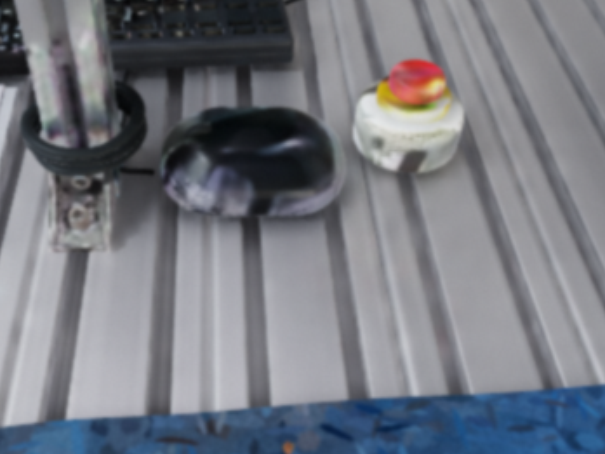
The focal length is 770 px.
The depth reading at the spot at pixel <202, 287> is 13.4 inches.
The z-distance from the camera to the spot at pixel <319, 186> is 14.2 inches.
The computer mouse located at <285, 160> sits 14.0 inches from the camera.
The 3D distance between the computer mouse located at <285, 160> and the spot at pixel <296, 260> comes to 1.8 inches.
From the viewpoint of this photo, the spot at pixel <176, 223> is 15.0 inches away.
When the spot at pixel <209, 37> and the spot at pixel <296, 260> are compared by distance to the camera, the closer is the spot at pixel <296, 260>.
